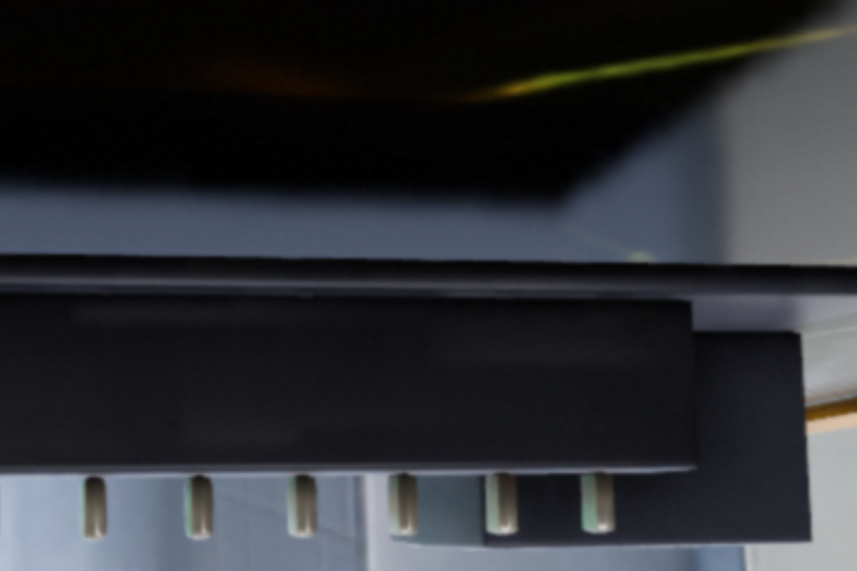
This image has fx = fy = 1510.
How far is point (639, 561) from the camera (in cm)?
148.5
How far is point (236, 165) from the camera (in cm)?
8.4
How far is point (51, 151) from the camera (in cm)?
8.1
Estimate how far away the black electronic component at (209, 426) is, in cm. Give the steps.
Actual size: about 1.3 cm
Endpoints: (208, 537), (212, 256)
Size in the image = sqrt((212 - 208)^2 + (537 - 256)^2) = 281 px
Depth = focal length * actual size / size in the image = 1510 * 1.3 / 281 = 7.0 cm
